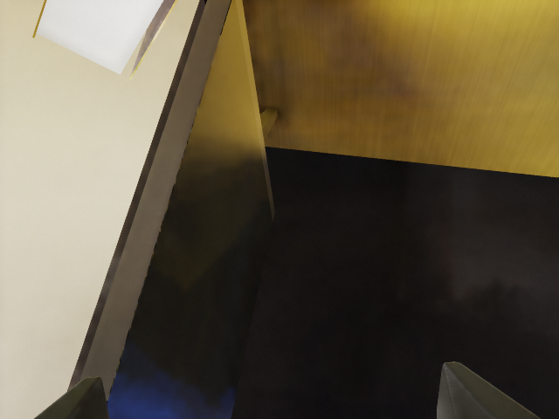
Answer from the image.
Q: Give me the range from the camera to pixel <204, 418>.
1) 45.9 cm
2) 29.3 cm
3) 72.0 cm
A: 1) 45.9 cm
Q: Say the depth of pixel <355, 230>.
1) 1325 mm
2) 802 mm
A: 2) 802 mm
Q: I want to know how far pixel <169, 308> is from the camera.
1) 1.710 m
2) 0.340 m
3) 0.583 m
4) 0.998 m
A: 2) 0.340 m
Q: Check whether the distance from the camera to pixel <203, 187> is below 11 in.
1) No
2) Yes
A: 1) No
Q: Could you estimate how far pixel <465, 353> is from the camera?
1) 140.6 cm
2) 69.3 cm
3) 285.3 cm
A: 2) 69.3 cm
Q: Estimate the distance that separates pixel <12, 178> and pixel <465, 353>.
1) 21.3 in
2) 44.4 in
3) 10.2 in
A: 1) 21.3 in
